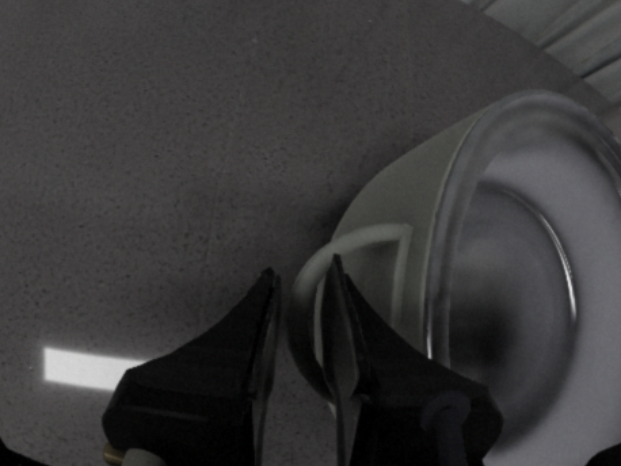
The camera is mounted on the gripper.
Okay, the surface at 400,35 versus the surface at 2,427: which one's closer to the camera?
Answer: The surface at 2,427
Find the depth of the surface at 46,446.
Answer: 7 in
How far away from the viewer does the surface at 11,197 sit?
Answer: 8 in
camera to the surface at 73,232 distance pls
Answer: 8 in
Is the surface at 316,281 or is the surface at 616,213 the farther one from the camera?
Answer: The surface at 616,213
How much is the distance from the surface at 616,213 to the surface at 2,427?
Answer: 18 in
Compute the norm of the vector from the surface at 316,281 to the surface at 46,446.
Answer: 10 in
